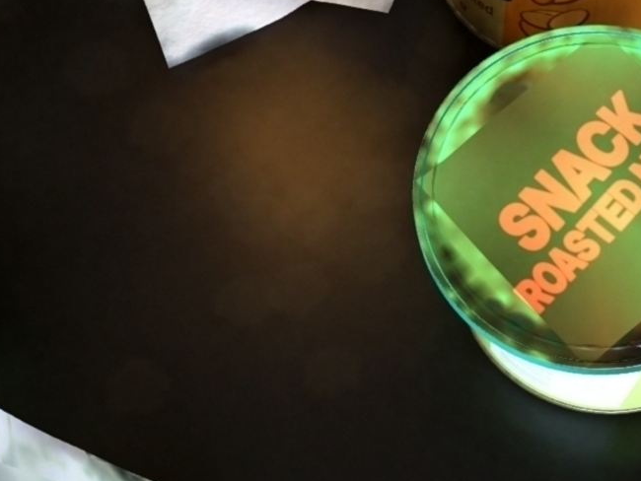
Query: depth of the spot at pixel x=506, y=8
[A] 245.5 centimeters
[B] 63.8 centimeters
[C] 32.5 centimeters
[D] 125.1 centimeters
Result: C
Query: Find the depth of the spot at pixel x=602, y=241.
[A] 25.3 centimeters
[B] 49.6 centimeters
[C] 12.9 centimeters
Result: A
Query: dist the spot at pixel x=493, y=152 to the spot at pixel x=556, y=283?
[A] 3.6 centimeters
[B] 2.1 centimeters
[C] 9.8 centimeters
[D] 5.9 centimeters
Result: A
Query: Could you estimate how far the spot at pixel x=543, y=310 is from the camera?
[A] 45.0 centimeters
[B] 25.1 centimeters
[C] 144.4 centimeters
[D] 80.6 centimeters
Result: B
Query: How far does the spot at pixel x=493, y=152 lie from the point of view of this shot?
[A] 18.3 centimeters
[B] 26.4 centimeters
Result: B
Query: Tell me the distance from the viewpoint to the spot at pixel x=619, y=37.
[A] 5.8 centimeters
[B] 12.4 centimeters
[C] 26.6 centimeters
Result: C
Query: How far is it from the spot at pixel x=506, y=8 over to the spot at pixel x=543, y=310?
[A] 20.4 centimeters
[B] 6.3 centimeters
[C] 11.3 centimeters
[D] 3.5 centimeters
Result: C
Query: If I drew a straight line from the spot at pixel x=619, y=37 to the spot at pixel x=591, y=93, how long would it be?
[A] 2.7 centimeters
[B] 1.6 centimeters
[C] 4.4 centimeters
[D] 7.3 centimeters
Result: B
